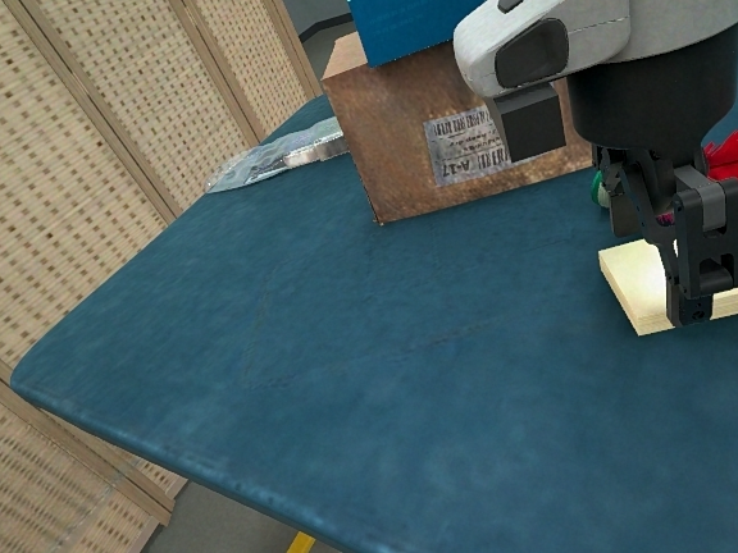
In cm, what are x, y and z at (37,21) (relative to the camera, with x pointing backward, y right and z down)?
(-96.8, -62.1, -48.0)

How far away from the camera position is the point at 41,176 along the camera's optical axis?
39.54 inches

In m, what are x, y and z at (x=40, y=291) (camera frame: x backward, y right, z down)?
(-1.025, -0.653, 0.029)

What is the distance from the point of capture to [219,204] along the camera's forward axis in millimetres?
750

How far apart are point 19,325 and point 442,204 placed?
0.915 metres

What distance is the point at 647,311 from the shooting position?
31.4 centimetres

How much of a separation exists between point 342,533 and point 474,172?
13.16 inches

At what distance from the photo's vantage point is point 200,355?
19.04 inches

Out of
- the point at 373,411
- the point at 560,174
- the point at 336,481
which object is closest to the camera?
the point at 336,481

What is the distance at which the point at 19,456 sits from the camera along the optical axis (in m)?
0.999

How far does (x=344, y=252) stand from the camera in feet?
1.727

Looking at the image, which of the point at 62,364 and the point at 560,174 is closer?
the point at 560,174

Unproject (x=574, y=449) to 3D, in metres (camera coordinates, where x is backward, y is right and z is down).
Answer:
(-0.285, 0.114, 0.096)

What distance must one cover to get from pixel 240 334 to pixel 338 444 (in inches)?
7.12

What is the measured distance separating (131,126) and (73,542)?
90.4 cm

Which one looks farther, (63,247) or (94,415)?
(63,247)

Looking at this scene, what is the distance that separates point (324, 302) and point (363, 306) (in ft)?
0.143

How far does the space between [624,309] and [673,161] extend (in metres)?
0.124

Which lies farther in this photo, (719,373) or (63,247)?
(63,247)

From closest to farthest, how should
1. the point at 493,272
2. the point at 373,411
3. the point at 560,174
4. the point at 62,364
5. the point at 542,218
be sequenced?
the point at 373,411
the point at 493,272
the point at 542,218
the point at 560,174
the point at 62,364

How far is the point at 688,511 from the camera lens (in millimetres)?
243

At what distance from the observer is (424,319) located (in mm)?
408

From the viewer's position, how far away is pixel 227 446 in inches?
15.10
